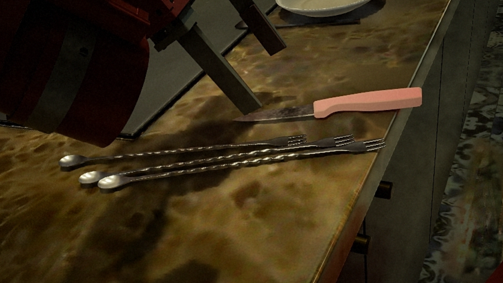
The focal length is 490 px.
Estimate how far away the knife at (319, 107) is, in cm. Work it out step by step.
True size: about 18.0 cm
Edges: (238, 117), (421, 95)
Size in pixels = sqrt((421 - 238)^2 + (117 - 95)^2) = 184 px
Depth = focal length * true size / size in pixels = 490 * 18.0 / 184 = 47.9 cm
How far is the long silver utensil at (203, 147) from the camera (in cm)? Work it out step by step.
True size: about 25.2 cm
Edges: (58, 162), (306, 138)
Size in pixels = sqrt((306 - 58)^2 + (162 - 138)^2) = 249 px
Depth = focal length * true size / size in pixels = 490 * 25.2 / 249 = 49.6 cm
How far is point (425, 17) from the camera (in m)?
0.642
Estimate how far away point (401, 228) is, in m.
0.839
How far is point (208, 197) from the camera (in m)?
0.409
